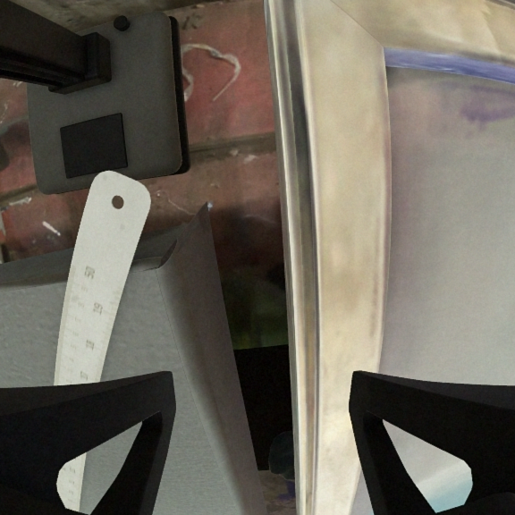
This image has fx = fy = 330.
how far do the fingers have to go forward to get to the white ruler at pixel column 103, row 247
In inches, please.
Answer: Something like 2.0 in.
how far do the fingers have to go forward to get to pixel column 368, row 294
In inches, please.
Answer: Something like 1.3 in.
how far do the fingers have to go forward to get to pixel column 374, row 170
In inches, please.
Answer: Something like 0.8 in.
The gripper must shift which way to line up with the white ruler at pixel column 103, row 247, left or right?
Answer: Looks like left.
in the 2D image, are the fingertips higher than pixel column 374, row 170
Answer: No.
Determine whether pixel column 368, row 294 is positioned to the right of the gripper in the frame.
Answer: yes
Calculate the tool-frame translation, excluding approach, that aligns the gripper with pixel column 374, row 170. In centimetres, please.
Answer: Shift 3.9 cm right and 6.9 cm up.
